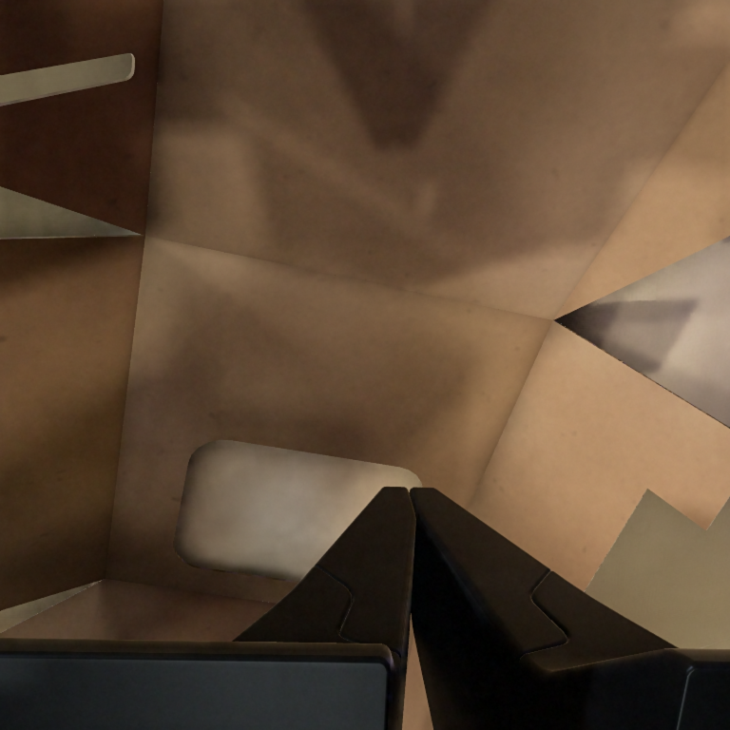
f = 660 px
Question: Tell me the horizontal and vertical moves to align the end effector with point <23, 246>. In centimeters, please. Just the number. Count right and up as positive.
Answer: [-7.2, 4.1]

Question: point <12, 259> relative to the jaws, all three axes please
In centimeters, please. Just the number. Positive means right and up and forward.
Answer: [-7.5, 3.8, 3.4]

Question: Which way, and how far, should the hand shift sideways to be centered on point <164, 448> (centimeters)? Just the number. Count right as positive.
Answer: -5.9

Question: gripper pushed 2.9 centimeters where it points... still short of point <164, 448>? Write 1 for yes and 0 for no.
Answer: 1

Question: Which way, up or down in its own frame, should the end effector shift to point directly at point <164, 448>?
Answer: down

